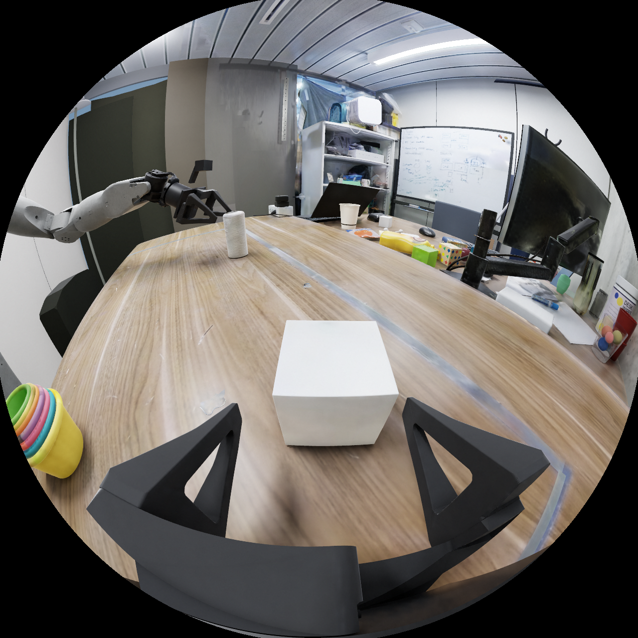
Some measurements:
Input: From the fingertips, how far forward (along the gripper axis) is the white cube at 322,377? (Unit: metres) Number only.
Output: 0.014
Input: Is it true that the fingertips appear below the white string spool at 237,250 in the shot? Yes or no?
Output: Yes.
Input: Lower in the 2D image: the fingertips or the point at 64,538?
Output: The point at 64,538.
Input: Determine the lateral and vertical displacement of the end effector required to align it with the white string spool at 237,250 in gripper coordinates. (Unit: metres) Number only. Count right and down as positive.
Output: (-0.170, -0.058)
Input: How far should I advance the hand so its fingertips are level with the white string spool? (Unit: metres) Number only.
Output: 0.399
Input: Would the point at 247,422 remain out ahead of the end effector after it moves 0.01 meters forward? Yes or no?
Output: Yes.
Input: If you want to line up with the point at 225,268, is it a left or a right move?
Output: left
